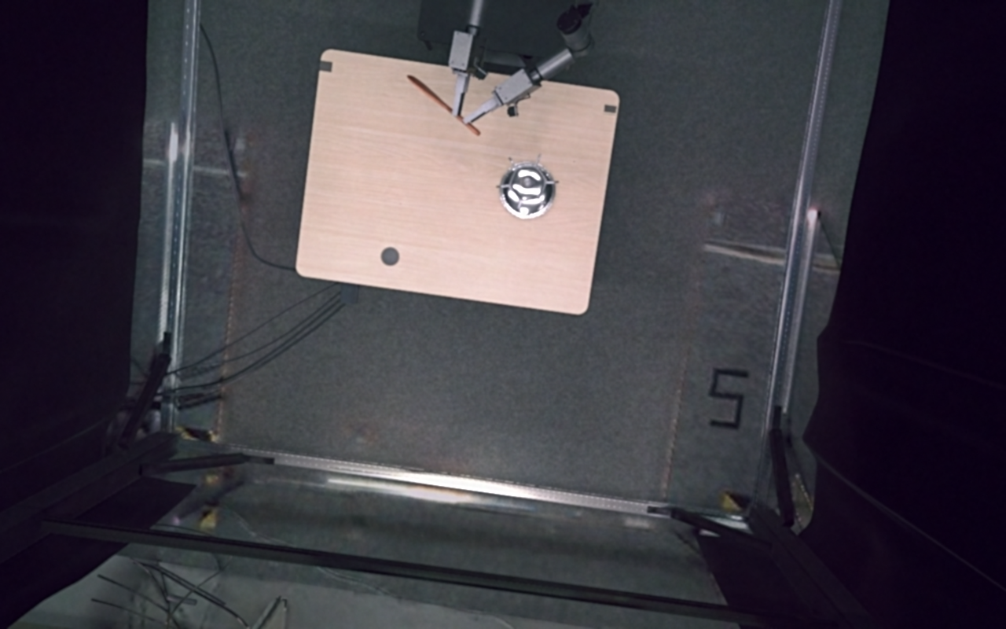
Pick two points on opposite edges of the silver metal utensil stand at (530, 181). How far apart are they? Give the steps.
Physical size: about 14.9 cm
Opposite edges: (501, 201), (548, 171)
Apparent size = sqrt((548 - 501)^2 + (201 - 171)^2) = 56 px
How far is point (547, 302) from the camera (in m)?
2.145
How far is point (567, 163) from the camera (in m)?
2.108
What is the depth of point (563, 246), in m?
2.129
